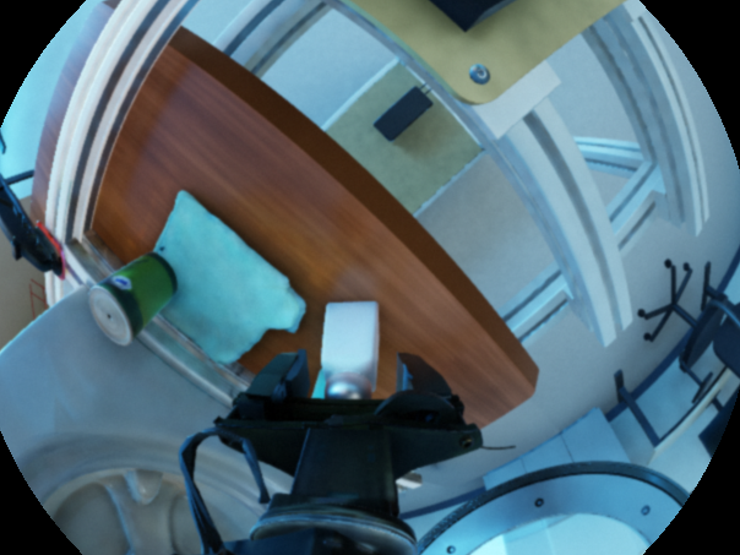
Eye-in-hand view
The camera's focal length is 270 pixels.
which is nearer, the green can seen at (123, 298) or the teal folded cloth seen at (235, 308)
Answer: the green can
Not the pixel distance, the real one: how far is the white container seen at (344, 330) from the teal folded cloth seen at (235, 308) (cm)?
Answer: approx. 8.3 centimeters
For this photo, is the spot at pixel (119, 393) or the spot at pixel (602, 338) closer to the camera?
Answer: the spot at pixel (119, 393)
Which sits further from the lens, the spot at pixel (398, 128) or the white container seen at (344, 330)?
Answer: the spot at pixel (398, 128)
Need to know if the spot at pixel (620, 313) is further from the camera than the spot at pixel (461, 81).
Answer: yes
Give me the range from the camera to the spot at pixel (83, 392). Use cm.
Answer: approx. 9.2 centimeters
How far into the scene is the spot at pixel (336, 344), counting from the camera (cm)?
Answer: approx. 14.8 centimeters
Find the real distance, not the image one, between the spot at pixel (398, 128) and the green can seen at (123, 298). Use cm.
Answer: approx. 68.0 centimeters
